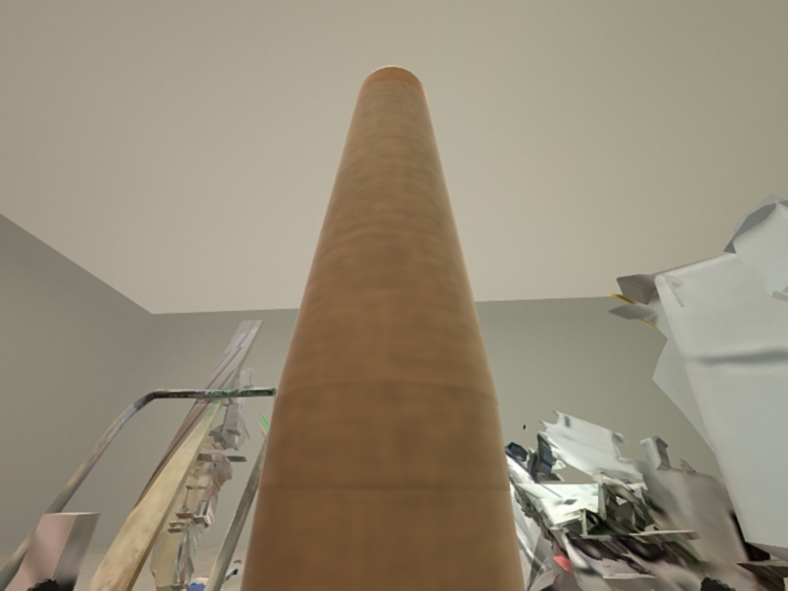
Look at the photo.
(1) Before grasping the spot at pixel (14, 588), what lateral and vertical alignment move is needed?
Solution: 26.5 cm left, 15.2 cm down
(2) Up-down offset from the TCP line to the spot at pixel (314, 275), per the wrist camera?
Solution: 5.4 cm up
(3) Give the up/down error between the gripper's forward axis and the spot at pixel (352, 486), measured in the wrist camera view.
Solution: 0.7 cm up
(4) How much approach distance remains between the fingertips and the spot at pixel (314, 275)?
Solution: 5.0 cm
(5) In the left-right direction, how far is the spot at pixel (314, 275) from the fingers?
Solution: 2.4 cm left
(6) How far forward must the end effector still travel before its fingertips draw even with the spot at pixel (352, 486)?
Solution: 1.0 cm
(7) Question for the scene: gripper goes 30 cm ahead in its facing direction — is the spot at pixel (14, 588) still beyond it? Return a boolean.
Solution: false
